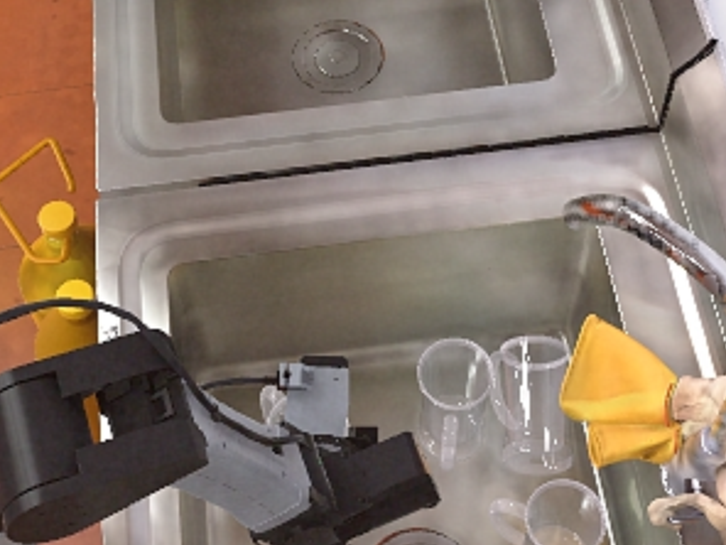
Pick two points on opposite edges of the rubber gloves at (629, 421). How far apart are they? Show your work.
Real span ≈ 10.0 cm
Endpoints: (612, 463), (657, 358)
Apparent span = √((657 - 612)² + (463 - 358)²) = 114 px
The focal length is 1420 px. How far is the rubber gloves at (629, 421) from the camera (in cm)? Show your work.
Distance from the camera = focal length · real span / apparent span = 1420 · 10.0 / 114 = 124.6 cm
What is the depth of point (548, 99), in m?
1.448
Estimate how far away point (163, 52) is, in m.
1.571
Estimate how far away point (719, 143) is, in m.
1.273
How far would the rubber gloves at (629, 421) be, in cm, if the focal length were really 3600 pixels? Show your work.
Distance from the camera = focal length · real span / apparent span = 3600 · 10.0 / 114 = 315.8 cm
